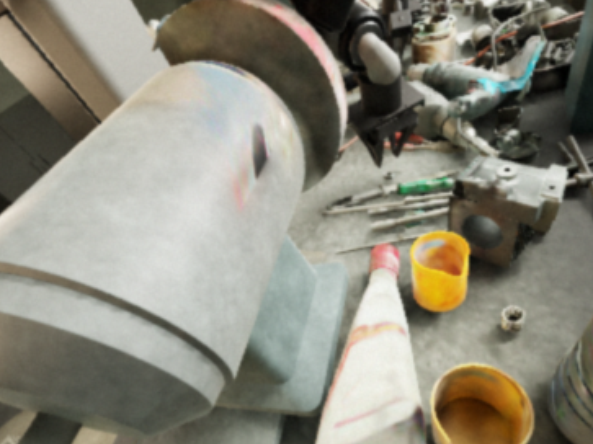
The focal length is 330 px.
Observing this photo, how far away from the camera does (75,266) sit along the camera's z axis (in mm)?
162

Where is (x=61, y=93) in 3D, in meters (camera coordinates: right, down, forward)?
(-0.426, -0.215, 0.711)

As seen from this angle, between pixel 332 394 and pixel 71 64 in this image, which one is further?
pixel 71 64

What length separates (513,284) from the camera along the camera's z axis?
35.6 centimetres

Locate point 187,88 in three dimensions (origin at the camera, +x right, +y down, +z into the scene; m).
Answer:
(-0.079, -0.092, 0.282)

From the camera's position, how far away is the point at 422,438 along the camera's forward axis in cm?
22.9

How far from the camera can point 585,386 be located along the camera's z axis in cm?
19.8

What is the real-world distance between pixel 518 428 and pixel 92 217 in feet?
1.091

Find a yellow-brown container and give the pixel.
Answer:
(463, 415)

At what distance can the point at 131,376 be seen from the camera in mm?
157

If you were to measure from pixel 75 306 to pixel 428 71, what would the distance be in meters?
0.789

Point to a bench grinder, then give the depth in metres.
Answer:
[216, 345], 0.185 metres

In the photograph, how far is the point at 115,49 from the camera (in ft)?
2.099

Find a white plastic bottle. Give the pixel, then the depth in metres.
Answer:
[379,443], 0.226 metres

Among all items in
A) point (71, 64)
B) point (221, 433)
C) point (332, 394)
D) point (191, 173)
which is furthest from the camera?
point (71, 64)

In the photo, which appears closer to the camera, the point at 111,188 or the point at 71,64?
the point at 111,188

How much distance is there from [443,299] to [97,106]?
0.657 metres

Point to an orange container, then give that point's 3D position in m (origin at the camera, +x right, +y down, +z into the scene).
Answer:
[446, 263], at (0.186, 0.057, 0.384)

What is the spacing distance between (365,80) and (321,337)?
33.3 centimetres

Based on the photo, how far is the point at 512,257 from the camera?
14.21 inches

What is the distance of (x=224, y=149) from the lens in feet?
0.826
